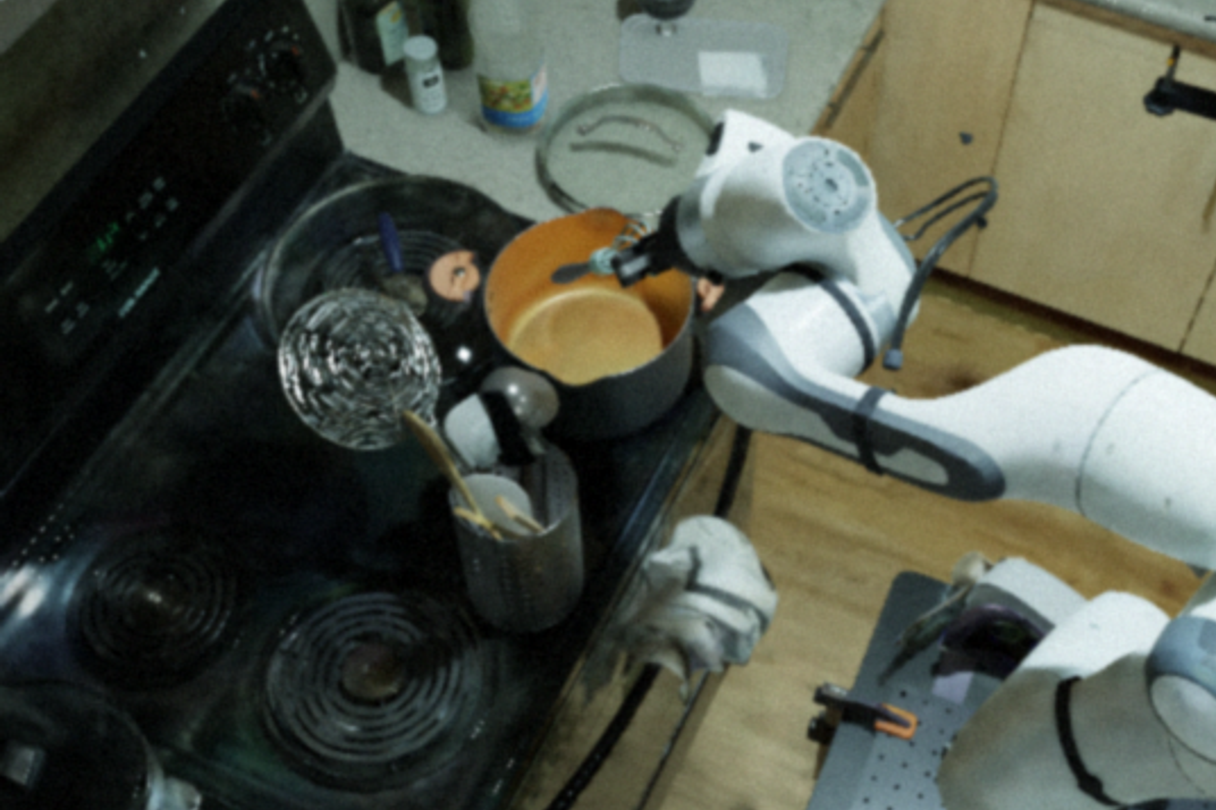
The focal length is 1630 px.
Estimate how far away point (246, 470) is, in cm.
176.5
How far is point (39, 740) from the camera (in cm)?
129.8
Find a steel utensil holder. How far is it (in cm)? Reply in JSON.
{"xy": [500, 570], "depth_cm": 156.0}
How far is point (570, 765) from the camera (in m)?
1.790
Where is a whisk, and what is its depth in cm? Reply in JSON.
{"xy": [593, 266], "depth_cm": 154.0}
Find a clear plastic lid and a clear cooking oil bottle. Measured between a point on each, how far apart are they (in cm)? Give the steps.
Clear plastic lid: at (708, 46), depth ≈ 221.4 cm
Clear cooking oil bottle: at (509, 112), depth ≈ 206.5 cm
Offset in the image plane ≈ 27.5 cm
Depth offset = 221.4 − 206.5 = 14.9 cm
Distance = √(offset in the image plane² + depth offset²) = √(27.5² + 14.9²) = 31.3 cm
